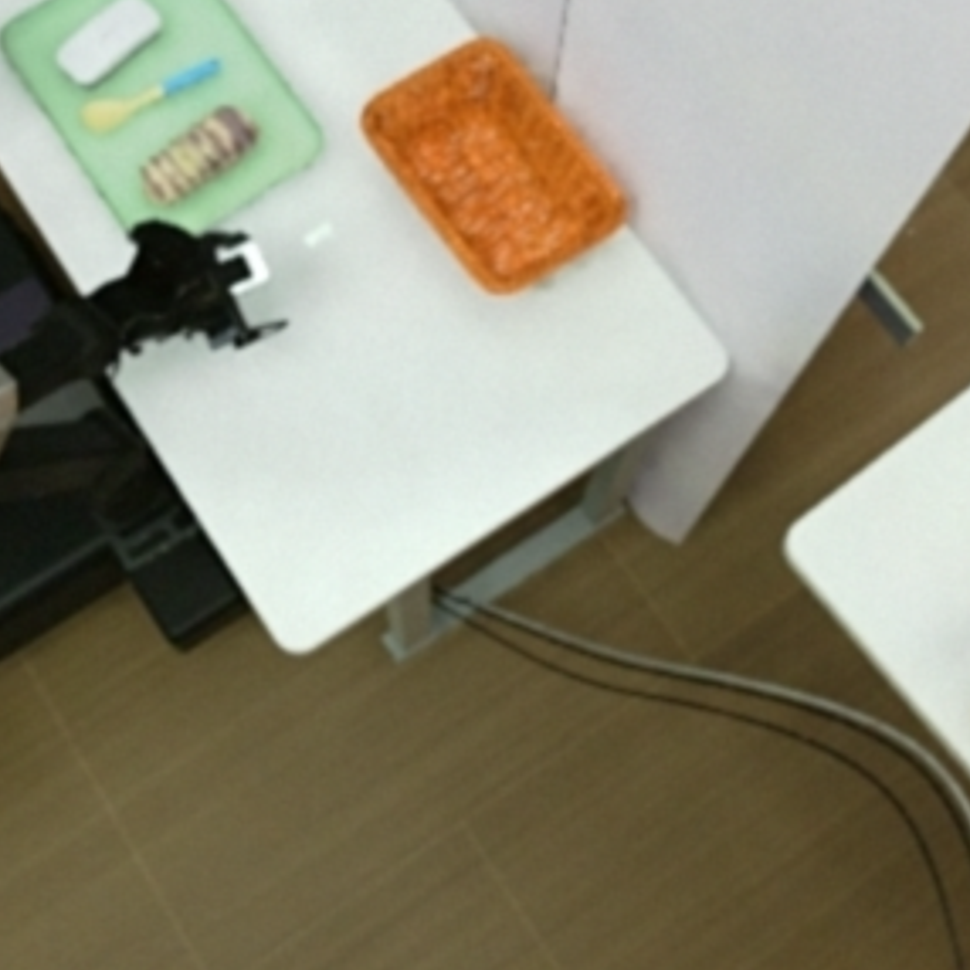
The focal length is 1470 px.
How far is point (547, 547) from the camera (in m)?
2.327
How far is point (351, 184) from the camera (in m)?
1.751
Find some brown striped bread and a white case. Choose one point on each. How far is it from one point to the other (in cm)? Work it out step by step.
Brown striped bread: at (171, 174), depth: about 171.2 cm
White case: at (130, 32), depth: about 178.6 cm
Gap across the image: about 19.4 cm
Depth gap = 178.6 - 171.2 = 7.4 cm
Straight-line distance = sqrt(gap across the image^2 + depth gap^2) = sqrt(19.4^2 + 7.4^2) = 20.8 cm
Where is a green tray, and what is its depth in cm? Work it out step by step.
Position in the image: (113, 167)
Edge pixels: (70, 152), (248, 30)
Size in pixels = sqrt((248 - 70)^2 + (152 - 30)^2) = 216 px
Actual size: about 26.7 cm
Depth = focal length * actual size / size in pixels = 1470 * 26.7 / 216 = 181.7 cm
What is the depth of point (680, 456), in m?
2.030
